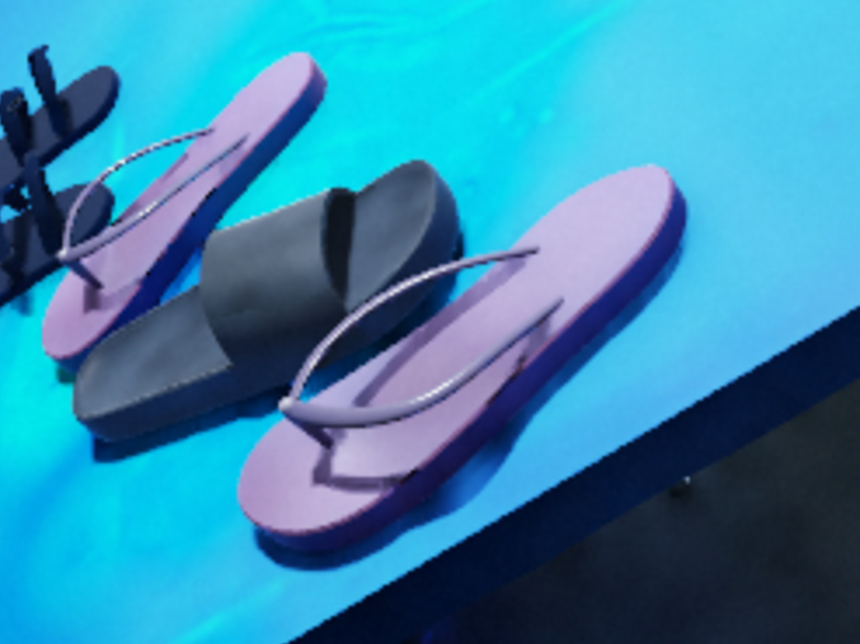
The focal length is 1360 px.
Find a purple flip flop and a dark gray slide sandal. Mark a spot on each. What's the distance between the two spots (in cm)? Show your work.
Purple flip flop: at (593, 238), depth ≈ 63.0 cm
Dark gray slide sandal: at (130, 377), depth ≈ 78.0 cm
Gap in the image plane ≈ 26.1 cm
Depth gap = 78.0 - 63.0 = 15.0 cm
Distance = sqrt(gap in the image plane^2 + depth gap^2) = sqrt(26.1^2 + 15.0^2) = 30.1 cm
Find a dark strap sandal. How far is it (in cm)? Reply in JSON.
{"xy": [102, 81], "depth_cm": 108.1}
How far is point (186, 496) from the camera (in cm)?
71.6
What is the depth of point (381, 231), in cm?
72.8
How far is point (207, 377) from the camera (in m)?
0.724
